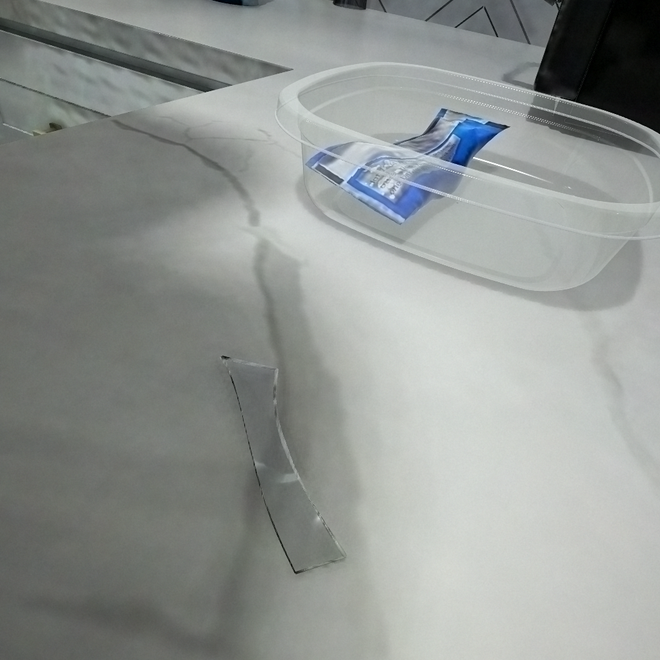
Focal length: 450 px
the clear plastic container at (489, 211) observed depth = 0.154 meters
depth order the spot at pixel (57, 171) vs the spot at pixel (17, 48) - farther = the spot at pixel (17, 48)
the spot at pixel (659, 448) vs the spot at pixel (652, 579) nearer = the spot at pixel (652, 579)
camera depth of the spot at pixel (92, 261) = 0.158 meters
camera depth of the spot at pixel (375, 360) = 0.140 meters
